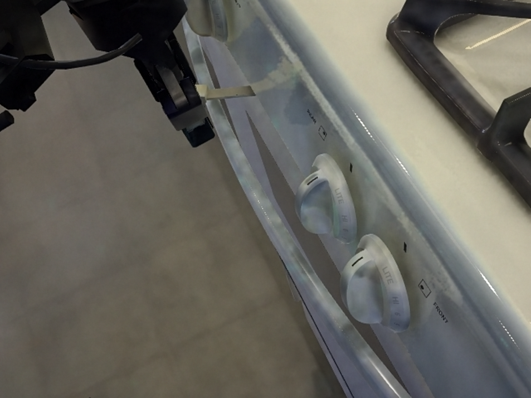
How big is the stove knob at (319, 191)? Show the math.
Actual size ≈ 4.8 cm
Opposite edges: (311, 167), (334, 237)
Apparent size = √((334 - 311)² + (237 - 167)²) = 74 px
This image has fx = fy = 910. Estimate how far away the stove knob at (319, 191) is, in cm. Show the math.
Depth = focal length · actual size / apparent size = 910 · 4.8 / 74 = 59.0 cm
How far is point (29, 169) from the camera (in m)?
2.004
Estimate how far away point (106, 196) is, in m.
1.882
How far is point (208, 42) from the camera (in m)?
0.996
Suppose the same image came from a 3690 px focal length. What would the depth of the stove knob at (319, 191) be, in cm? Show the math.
Depth = focal length · actual size / apparent size = 3690 · 4.8 / 74 = 239.4 cm
